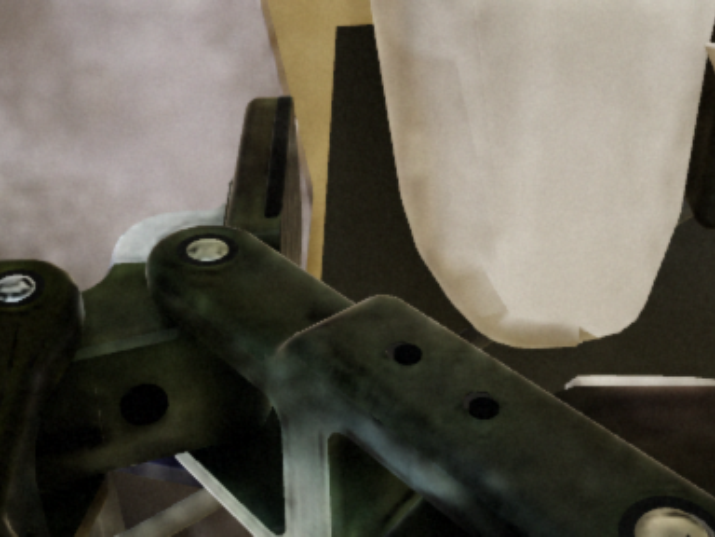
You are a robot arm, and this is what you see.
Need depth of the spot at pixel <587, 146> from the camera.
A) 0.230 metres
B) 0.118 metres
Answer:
A) 0.230 metres
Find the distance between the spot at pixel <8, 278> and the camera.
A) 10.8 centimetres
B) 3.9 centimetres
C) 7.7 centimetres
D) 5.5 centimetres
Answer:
A) 10.8 centimetres
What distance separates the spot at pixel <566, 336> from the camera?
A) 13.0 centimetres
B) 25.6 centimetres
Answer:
B) 25.6 centimetres
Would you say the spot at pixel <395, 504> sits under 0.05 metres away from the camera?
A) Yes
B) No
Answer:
B) No
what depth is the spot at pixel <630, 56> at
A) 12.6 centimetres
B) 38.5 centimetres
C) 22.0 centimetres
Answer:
C) 22.0 centimetres
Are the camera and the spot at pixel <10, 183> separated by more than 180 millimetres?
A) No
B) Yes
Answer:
B) Yes
